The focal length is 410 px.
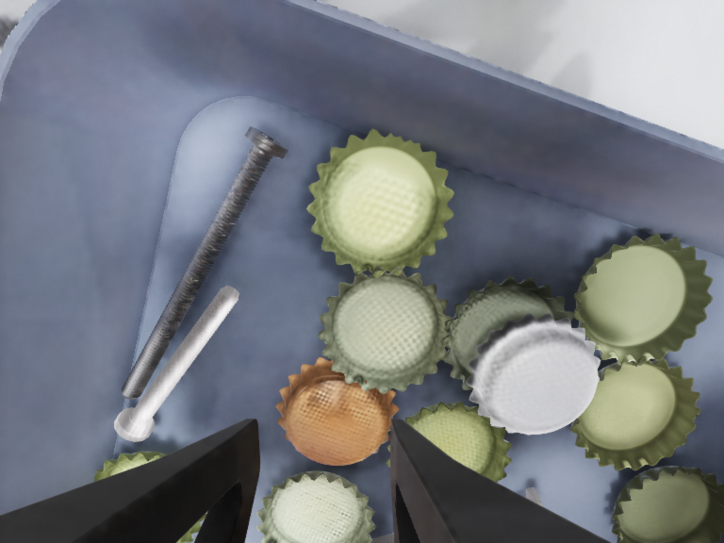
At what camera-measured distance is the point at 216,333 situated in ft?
0.338

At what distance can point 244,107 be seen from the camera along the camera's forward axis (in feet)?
0.296

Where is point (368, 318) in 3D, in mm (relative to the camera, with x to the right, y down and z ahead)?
(2, 12, 101)

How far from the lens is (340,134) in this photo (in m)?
0.092

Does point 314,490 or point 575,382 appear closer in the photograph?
point 575,382

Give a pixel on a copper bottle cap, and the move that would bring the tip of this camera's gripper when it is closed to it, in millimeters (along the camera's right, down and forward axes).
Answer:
[317, 424], offset (-2, -3, 4)

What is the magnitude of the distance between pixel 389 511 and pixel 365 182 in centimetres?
9.2

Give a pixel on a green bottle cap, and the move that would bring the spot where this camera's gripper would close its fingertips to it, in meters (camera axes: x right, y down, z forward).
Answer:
(654,272), offset (0.080, -0.042, 0.000)

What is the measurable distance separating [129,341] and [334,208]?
0.060 meters

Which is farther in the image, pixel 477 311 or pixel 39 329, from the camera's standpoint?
pixel 477 311

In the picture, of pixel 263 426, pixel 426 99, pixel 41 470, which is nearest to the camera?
pixel 426 99

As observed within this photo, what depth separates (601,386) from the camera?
4.15 inches

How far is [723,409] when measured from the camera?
0.356 ft

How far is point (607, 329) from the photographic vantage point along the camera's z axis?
0.102 m

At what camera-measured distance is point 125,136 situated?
0.076 metres

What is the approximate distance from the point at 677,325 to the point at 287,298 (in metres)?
0.096

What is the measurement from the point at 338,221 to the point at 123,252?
47mm

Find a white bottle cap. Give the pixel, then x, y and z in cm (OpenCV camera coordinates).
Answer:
(537, 389), at (4.0, 2.7, 9.2)

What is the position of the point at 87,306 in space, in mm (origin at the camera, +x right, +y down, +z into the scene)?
(-56, 7, 82)

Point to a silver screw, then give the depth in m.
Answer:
(125, 424), 0.101 m

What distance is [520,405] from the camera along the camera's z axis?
9.4 centimetres
